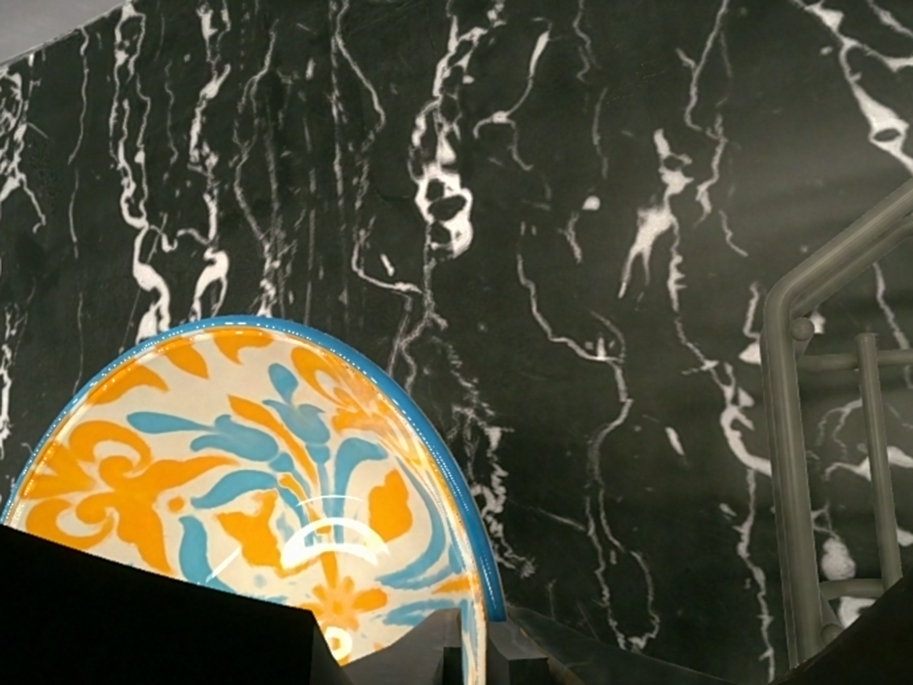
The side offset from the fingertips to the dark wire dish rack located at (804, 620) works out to 59 mm to the right.
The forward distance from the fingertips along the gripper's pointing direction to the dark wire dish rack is 9 mm.
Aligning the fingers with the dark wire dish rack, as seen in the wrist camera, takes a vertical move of 18 mm down.
